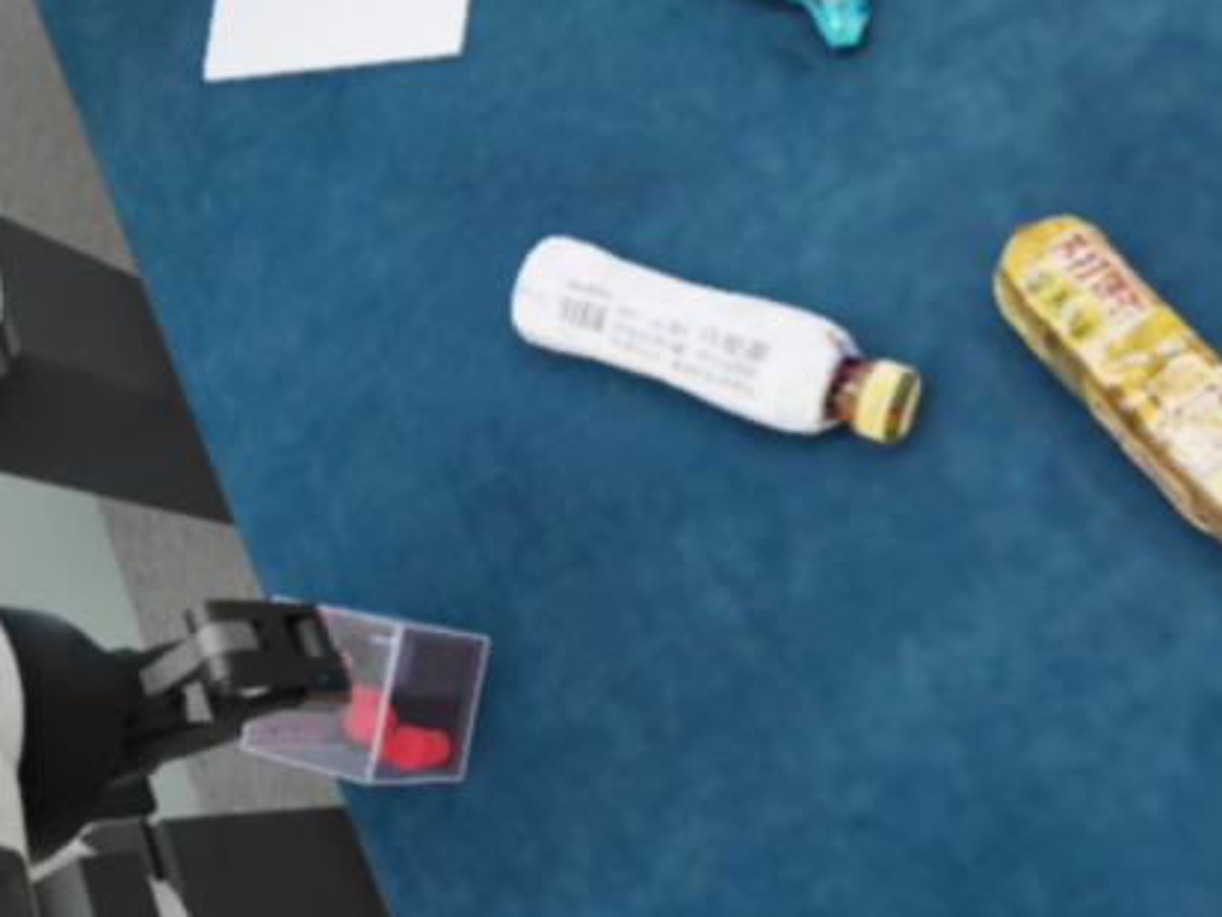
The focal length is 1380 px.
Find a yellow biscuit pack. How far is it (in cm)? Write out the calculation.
Position in the image: (1152, 403)
Edge pixels: (1107, 428), (1200, 340)
Size in the image = √((1200 - 1107)² + (428 - 340)²) = 128 px
Real size ≈ 5.9 cm
Distance = focal length × real size / size in the image = 1380 × 5.9 / 128 = 63.6 cm
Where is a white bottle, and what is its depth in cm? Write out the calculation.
Position in the image: (581, 300)
Edge pixels: (518, 279), (863, 394)
Size in the image = √((863 - 518)² + (394 - 279)²) = 364 px
Real size ≈ 20.0 cm
Distance = focal length × real size / size in the image = 1380 × 20.0 / 364 = 75.8 cm
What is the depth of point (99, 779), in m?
0.392
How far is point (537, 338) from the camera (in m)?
0.789
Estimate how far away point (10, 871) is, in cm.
33.6
